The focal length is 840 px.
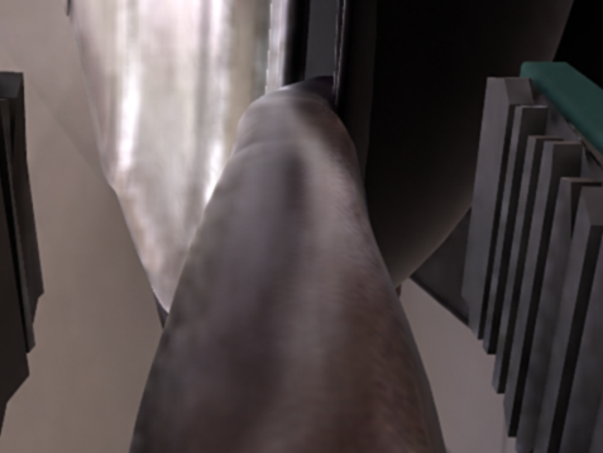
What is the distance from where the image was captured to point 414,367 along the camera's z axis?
0.044m

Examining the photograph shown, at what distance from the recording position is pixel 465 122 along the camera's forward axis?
0.161 meters

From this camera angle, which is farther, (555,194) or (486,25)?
(486,25)

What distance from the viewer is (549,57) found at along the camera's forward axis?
191mm

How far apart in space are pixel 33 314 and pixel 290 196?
0.099 feet

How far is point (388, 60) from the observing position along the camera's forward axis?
13.5cm

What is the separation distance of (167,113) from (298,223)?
0.441 feet

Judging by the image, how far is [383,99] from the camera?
0.139 metres

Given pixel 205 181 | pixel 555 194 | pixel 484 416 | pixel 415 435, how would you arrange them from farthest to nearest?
pixel 484 416 > pixel 205 181 > pixel 555 194 > pixel 415 435

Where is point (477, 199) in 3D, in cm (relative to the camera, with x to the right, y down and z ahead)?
(1.6, -0.3, 7.9)

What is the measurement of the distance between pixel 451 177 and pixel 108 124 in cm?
10.6

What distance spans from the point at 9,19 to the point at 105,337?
0.173m

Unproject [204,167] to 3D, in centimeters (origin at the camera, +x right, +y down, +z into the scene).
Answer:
(-2.1, -1.3, 18.2)

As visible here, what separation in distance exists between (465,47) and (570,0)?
2.28 inches

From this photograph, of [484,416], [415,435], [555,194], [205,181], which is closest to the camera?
[415,435]

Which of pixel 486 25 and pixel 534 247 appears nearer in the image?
pixel 534 247

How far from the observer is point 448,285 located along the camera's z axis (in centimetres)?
30.5

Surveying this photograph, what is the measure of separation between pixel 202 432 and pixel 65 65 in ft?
1.299

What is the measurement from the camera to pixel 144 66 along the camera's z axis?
0.637 ft

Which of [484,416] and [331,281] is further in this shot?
[484,416]

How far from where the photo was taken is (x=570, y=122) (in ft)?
0.210

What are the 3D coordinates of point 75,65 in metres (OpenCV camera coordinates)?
(-0.111, -0.079, 0.408)

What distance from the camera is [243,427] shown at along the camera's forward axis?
37 millimetres
